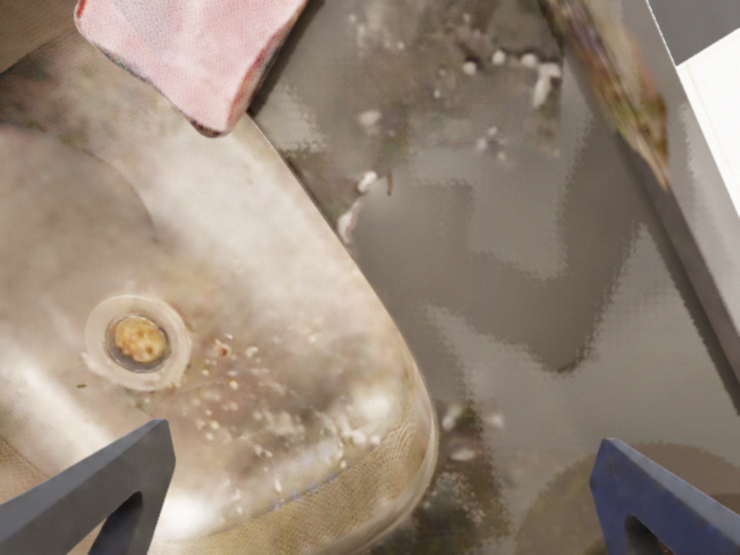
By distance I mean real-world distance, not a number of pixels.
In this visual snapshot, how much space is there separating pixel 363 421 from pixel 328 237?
0.147 meters

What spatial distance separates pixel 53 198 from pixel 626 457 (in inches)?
14.74

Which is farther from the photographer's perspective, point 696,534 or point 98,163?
point 98,163

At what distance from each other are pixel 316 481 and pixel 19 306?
0.264m

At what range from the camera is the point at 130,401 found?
1.251 feet

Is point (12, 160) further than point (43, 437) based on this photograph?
No

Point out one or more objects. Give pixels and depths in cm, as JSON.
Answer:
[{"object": "sink drain strainer", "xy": [145, 334], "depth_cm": 37.3}]

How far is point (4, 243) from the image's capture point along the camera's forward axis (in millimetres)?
343

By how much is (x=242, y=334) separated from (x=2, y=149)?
202mm

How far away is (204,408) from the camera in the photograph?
38.2cm

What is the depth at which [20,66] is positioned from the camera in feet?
0.894

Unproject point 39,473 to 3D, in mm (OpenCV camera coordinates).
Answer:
(-252, 149, 357)

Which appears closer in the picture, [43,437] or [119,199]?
[119,199]

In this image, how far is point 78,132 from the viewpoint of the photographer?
31.5 centimetres

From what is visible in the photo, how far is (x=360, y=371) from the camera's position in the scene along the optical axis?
0.362m

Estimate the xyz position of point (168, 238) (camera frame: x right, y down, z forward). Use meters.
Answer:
(-0.146, -0.028, 0.339)

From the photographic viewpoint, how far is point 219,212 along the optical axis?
0.330 meters

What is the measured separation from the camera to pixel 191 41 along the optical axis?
180 millimetres
